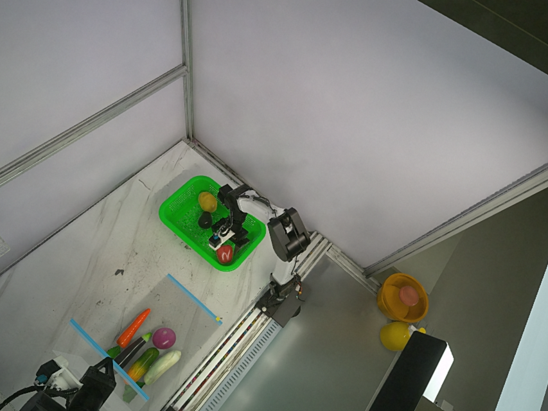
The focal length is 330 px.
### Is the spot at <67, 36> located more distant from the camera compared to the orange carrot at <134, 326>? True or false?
false

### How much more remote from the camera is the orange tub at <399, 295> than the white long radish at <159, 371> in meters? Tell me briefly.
About 0.219 meters further away.

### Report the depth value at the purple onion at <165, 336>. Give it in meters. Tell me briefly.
1.071 meters, roughly.

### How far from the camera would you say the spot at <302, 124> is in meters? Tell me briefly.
1.036 meters or so.

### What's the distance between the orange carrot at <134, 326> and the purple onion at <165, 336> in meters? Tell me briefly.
0.113 meters or so.

